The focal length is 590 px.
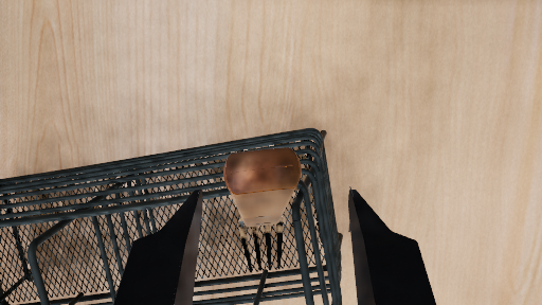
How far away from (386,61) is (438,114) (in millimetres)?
42

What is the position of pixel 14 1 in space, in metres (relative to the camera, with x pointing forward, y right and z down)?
(0.343, -0.150, -0.088)

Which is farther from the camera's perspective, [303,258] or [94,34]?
[94,34]

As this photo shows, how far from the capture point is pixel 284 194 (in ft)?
0.471

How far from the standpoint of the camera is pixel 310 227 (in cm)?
21.8

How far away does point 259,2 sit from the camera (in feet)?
1.071

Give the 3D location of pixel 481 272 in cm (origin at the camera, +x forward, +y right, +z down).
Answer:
(34.5, 12.3, 7.1)

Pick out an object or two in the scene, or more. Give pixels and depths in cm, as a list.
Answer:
- black wire cutlery basket [194,155]: 29.7 cm

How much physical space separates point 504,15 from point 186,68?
17.6 cm

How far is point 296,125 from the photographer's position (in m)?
0.339

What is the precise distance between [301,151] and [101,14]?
0.516ft

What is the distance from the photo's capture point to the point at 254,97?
339 millimetres

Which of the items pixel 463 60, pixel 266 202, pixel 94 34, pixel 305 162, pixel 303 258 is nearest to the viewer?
pixel 266 202

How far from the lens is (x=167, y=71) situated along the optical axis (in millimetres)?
341

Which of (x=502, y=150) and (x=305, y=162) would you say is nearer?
(x=305, y=162)

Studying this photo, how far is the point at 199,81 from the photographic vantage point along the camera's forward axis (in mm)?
340

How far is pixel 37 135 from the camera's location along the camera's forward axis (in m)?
0.359

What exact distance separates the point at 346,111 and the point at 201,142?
87 millimetres
